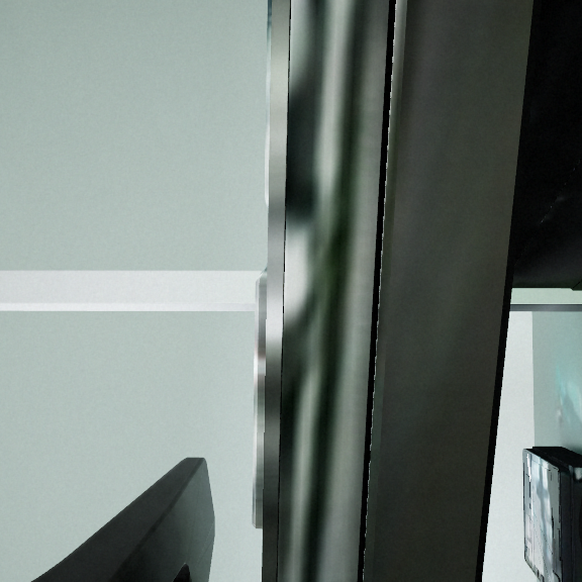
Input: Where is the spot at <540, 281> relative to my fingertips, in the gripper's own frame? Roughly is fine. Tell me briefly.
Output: You'd move 5 cm right, 5 cm down and 15 cm forward.
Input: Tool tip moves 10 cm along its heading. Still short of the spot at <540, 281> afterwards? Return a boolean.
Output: True
